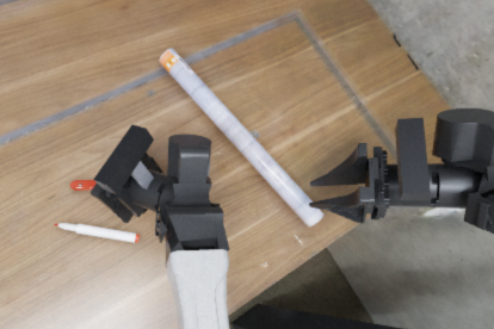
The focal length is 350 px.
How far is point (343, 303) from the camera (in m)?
1.552
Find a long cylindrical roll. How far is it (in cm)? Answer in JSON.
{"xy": [171, 66], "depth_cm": 69.4}
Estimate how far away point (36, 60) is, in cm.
67.5
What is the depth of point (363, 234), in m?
1.345
